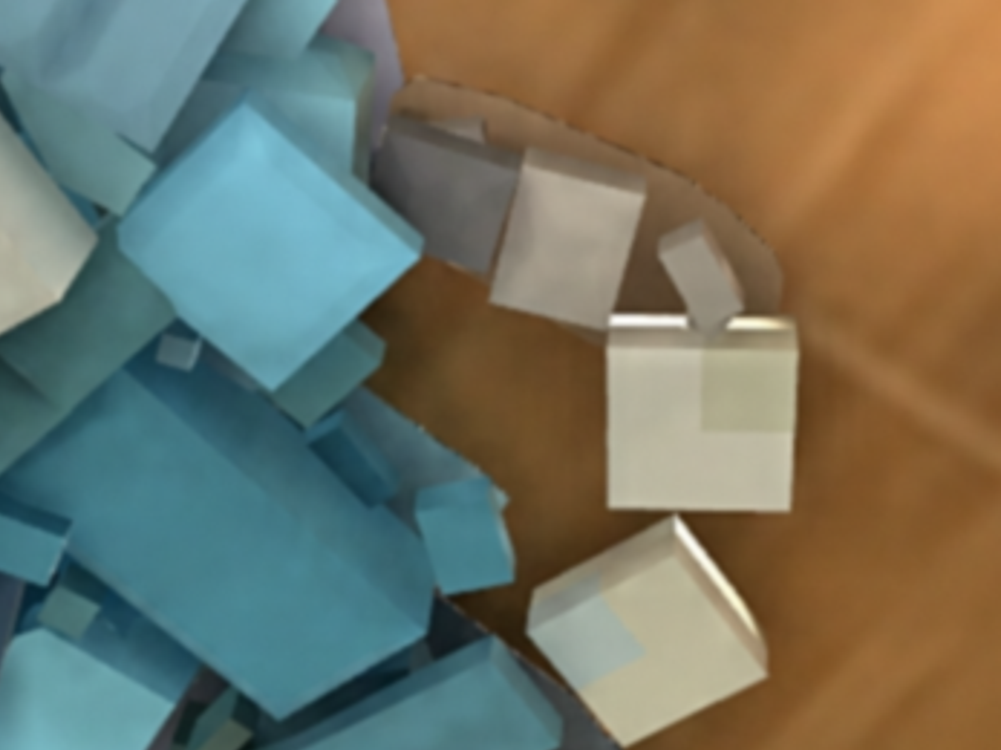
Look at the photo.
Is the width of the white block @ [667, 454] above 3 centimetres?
No.
